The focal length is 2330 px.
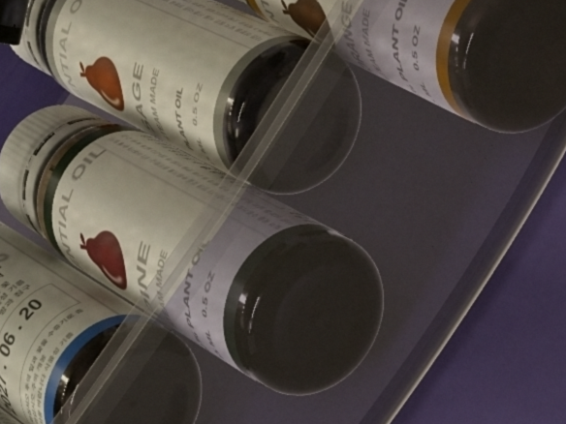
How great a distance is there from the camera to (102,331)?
1.098ft

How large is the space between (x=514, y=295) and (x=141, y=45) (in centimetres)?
7.7

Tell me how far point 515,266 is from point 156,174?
2.22 inches

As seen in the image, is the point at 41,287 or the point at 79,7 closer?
the point at 41,287

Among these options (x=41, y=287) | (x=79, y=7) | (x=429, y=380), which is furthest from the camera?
(x=79, y=7)

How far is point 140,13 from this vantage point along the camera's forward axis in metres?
0.368

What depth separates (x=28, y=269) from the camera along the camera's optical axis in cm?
35.6

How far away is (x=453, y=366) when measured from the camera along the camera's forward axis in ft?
1.059

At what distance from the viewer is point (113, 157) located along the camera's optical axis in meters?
0.354

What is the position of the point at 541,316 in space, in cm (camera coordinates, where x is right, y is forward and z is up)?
(3.5, 31.7, -1.4)

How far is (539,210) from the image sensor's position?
0.328 meters

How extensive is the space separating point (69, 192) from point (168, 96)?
2.1 centimetres

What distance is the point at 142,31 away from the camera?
0.364 metres

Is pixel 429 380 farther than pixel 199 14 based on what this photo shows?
No

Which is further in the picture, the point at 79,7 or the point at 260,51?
the point at 79,7

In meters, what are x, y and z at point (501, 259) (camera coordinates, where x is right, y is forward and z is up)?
(0.031, 0.327, -0.007)

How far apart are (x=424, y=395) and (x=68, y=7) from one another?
0.327 feet

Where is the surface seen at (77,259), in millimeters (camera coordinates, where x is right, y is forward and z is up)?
(-32, 358, -7)

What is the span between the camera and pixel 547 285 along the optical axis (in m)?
0.320

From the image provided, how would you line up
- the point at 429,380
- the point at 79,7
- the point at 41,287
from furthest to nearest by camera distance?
the point at 79,7 > the point at 41,287 > the point at 429,380

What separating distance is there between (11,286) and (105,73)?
0.132ft

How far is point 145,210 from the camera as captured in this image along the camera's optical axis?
0.340 metres

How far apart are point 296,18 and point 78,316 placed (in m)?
0.056
